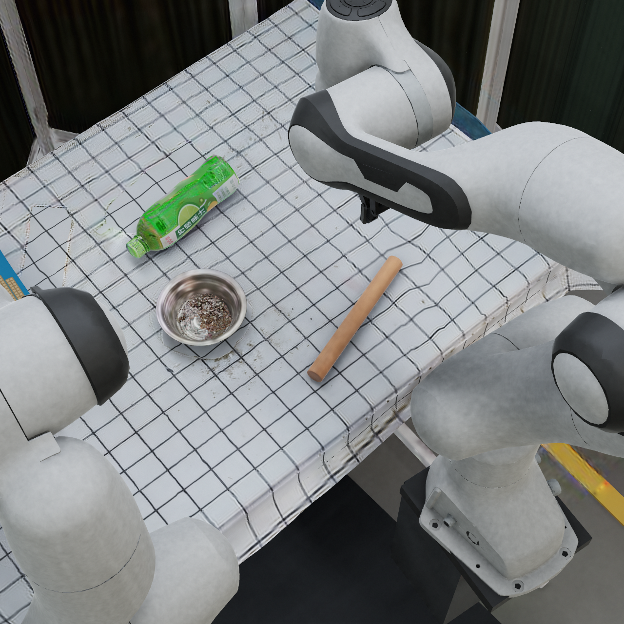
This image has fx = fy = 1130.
Query: What's the steel bowl at (169, 297)'s width (meters)? Answer in a sentence.
Result: The physical width of the steel bowl at (169, 297) comes out to 0.14 metres.
Query: Straight-line distance, the green drink bottle at (186, 211) to the steel bowl at (169, 297) (meters)? Answer in a sentence.
Result: The real-world distance between the green drink bottle at (186, 211) and the steel bowl at (169, 297) is approximately 0.15 metres.
